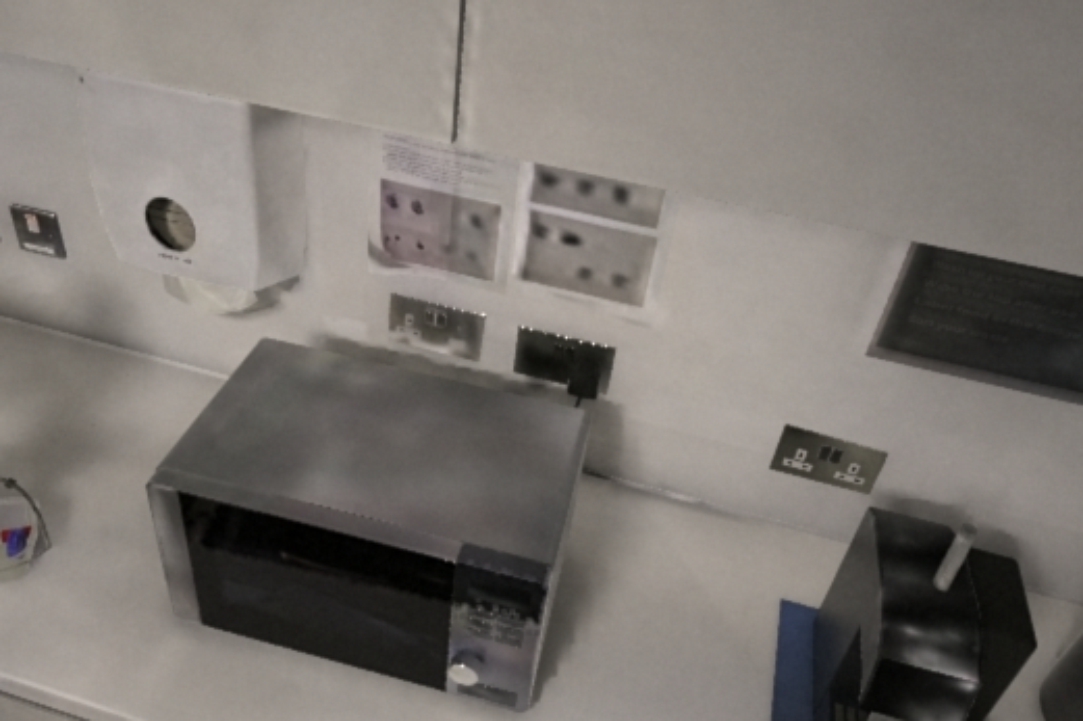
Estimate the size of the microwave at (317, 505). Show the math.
Real span ≈ 45.6 cm
Edges: (157, 467), (563, 564)
Span in pixels = sqrt((563 - 157)^2 + (564 - 467)^2) = 417 px
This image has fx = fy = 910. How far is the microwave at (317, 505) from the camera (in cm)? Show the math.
Depth = focal length * real span / span in pixels = 910 * 45.6 / 417 = 99.5 cm
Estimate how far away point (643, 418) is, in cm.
134.0
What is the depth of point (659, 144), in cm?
79.9
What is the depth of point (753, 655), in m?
1.188
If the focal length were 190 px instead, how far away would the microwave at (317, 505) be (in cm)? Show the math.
Depth = focal length * real span / span in pixels = 190 * 45.6 / 417 = 20.8 cm
